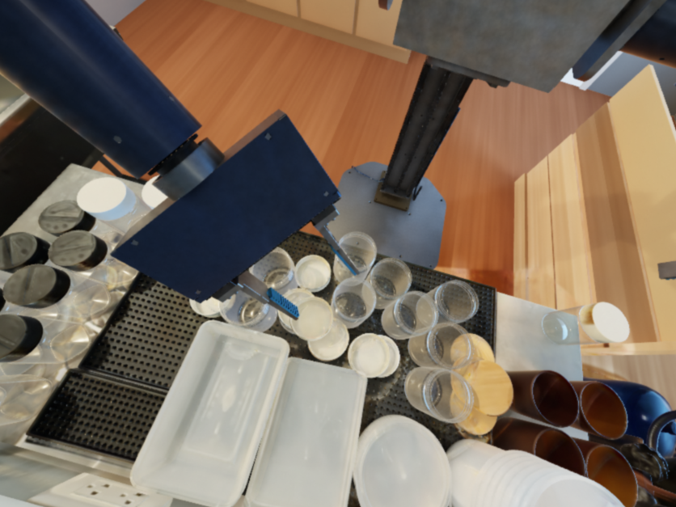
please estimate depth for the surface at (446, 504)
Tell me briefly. Looks like 11.5 in.
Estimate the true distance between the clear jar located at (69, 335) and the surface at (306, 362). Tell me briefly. The distance is about 12.8 in.
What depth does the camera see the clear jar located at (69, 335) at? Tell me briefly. That's 14.4 in.
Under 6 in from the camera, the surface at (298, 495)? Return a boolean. false
